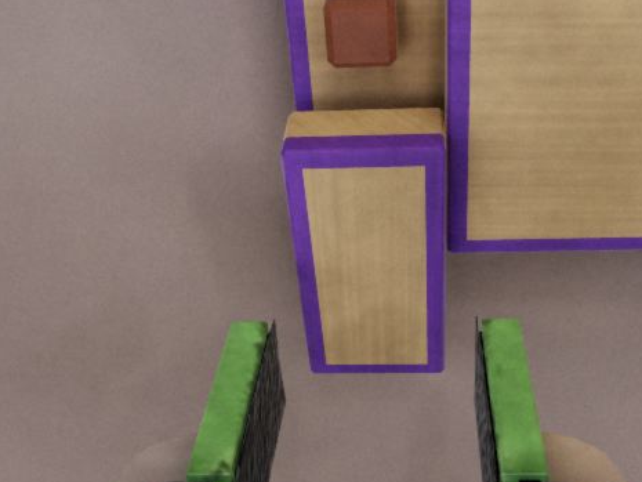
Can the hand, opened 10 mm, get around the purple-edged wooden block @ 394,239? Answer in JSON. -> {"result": false}
